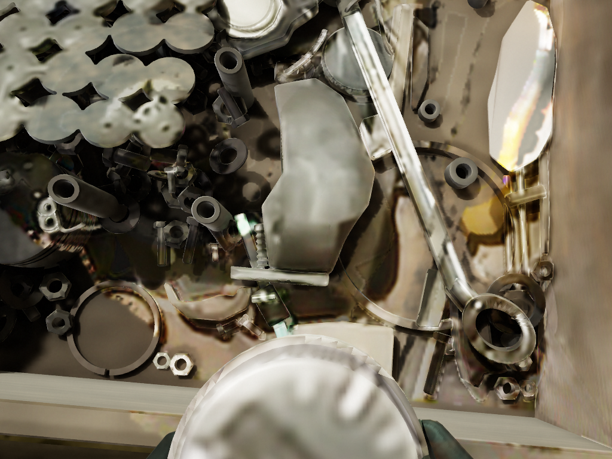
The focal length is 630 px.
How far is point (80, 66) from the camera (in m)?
0.262
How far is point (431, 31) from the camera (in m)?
0.323
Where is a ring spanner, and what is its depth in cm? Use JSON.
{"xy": [401, 143], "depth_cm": 29.1}
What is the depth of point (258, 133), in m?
0.315
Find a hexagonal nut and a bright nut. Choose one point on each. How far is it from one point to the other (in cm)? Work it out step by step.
Hexagonal nut: at (516, 386), depth: about 29.0 cm
Bright nut: at (173, 362), depth: about 29.3 cm
Gap in the image plane: about 16.0 cm
Depth gap = 29.3 - 29.0 = 0.3 cm
Straight-line distance = sqrt(gap in the image plane^2 + depth gap^2) = sqrt(16.0^2 + 0.3^2) = 16.0 cm
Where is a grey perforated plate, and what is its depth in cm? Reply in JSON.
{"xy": [83, 20], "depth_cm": 27.2}
